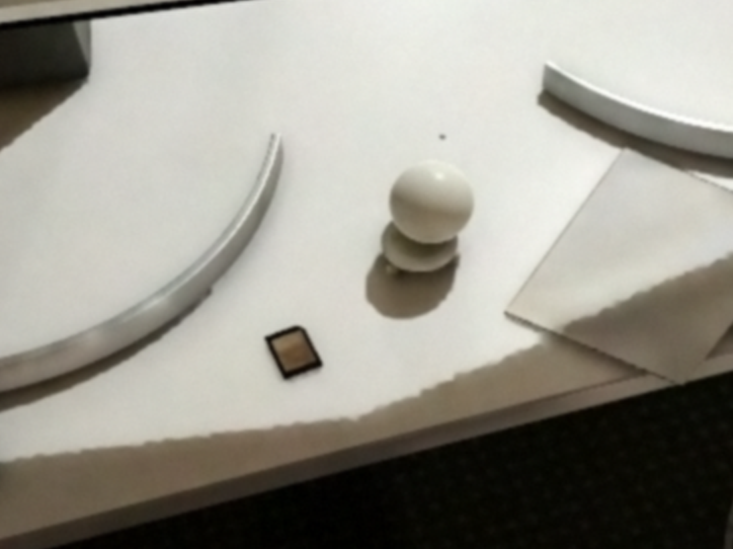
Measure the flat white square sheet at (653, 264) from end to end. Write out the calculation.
Physical span ≈ 11.3 cm
Edge pixels: (579, 210), (732, 323)
Span in the image = √((732 − 579)² + (323 − 210)²) = 190 px
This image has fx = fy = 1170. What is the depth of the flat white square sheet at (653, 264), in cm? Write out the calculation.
Depth = focal length × physical span ÷ span in the image = 1170 × 11.3 ÷ 190 = 69.6 cm
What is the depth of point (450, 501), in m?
1.475
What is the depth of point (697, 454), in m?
1.481
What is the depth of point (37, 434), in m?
0.651
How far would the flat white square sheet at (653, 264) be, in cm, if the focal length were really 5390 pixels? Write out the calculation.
Depth = focal length × physical span ÷ span in the image = 5390 × 11.3 ÷ 190 = 320.6 cm
